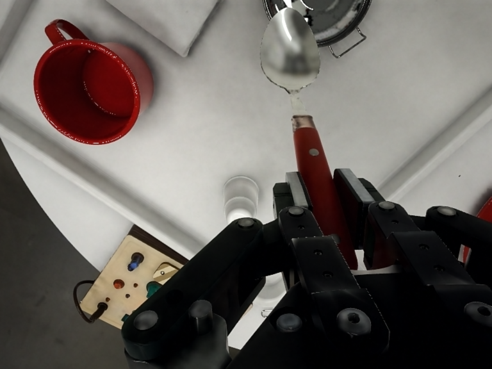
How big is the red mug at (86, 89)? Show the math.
Physical span ≈ 9.3 cm
Edge pixels: (67, 137), (106, 43)
Apparent span = √((106 - 67)² + (137 - 43)²) = 102 px
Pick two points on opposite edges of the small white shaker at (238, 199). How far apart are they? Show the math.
Physical span ≈ 4.0 cm
Edge pixels: (223, 200), (258, 199)
Apparent span = √((258 - 223)² + (200 - 199)²) = 35 px
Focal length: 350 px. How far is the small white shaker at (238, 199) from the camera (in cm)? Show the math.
Depth = focal length · physical span / apparent span = 350 · 4.0 / 35 = 40.0 cm
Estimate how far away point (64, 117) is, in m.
0.33
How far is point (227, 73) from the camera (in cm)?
37.3
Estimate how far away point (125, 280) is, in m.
0.46
